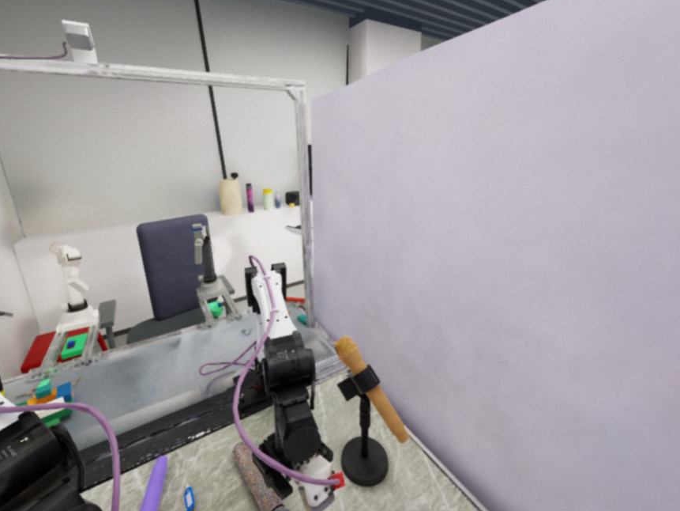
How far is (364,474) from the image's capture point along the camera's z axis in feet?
2.36

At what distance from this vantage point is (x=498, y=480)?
0.68 m

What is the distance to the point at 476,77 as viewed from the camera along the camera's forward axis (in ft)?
1.83

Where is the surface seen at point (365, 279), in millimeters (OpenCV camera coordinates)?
(70, 65, 954)

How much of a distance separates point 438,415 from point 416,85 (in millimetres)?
786

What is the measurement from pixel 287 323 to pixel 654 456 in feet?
1.81

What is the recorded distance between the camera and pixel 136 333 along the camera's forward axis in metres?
1.71

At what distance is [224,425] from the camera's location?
84.7 cm

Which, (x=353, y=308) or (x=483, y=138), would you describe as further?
(x=353, y=308)

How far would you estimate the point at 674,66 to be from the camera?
0.36 meters

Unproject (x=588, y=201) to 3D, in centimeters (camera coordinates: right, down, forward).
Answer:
(36.1, -8.4, 46.0)

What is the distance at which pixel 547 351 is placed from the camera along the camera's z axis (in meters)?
0.55

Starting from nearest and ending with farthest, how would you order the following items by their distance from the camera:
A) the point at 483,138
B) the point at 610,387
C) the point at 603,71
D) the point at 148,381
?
the point at 603,71, the point at 610,387, the point at 483,138, the point at 148,381

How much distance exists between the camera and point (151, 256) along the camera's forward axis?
168.4 cm

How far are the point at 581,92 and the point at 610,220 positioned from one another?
189mm

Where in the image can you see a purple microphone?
[149,508]

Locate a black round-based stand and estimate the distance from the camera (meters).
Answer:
(362,462), 0.742 meters

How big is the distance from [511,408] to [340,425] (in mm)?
430

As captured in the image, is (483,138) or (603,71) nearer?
(603,71)

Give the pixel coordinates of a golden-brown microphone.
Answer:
(376, 398)
